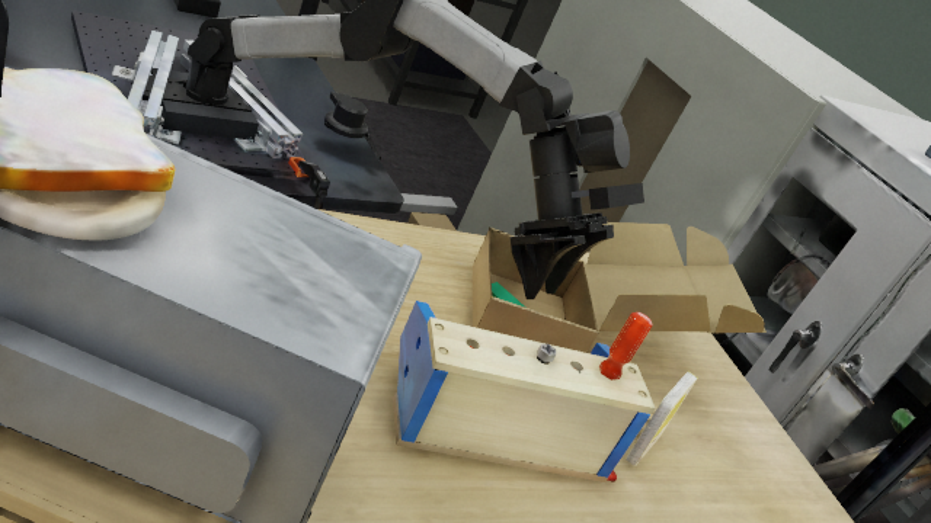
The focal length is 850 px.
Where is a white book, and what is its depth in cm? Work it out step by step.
Position in the image: (669, 407)
Edge pixels: (631, 464), (690, 372)
Span in pixels = sqrt((690 - 631)^2 + (464 - 372)^2) = 109 px
True span ≈ 13.1 cm
Distance = focal length * true span / span in pixels = 850 * 13.1 / 109 = 102.2 cm
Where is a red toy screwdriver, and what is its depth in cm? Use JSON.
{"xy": [633, 327], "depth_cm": 87.5}
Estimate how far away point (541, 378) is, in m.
0.863
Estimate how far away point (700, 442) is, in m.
1.089
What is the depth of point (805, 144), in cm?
174.2
